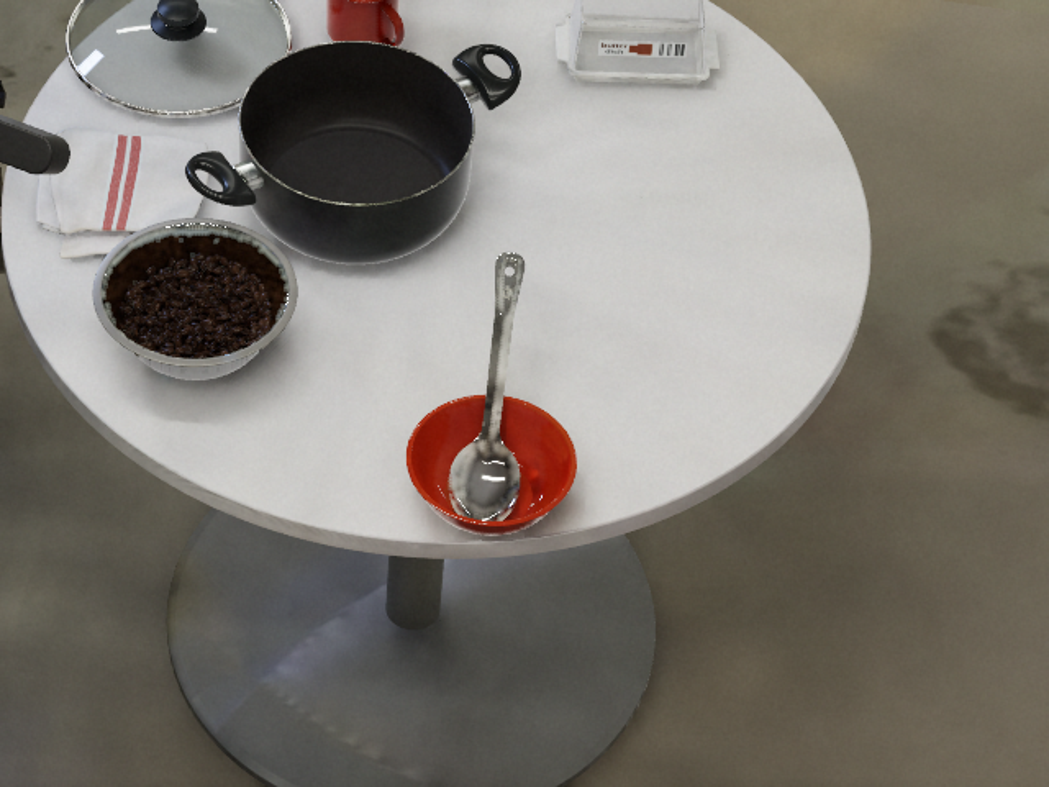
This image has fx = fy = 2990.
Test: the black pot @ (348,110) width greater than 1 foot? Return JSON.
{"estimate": false}
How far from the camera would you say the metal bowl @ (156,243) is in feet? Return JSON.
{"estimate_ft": 9.9}
